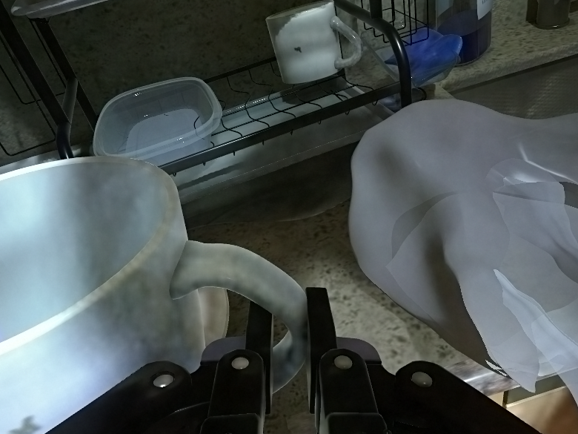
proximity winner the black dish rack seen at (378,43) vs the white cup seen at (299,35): the white cup
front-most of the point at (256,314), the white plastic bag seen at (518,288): the point at (256,314)
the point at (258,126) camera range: 27.4 in
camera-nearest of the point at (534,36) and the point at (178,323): the point at (178,323)
